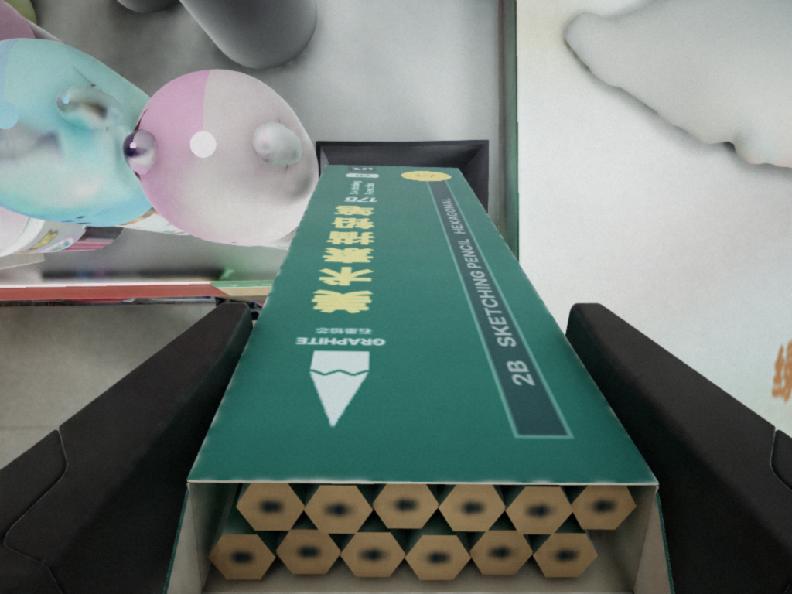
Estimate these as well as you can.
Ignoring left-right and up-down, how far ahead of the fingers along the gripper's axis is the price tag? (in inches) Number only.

9.0

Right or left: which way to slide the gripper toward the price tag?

left

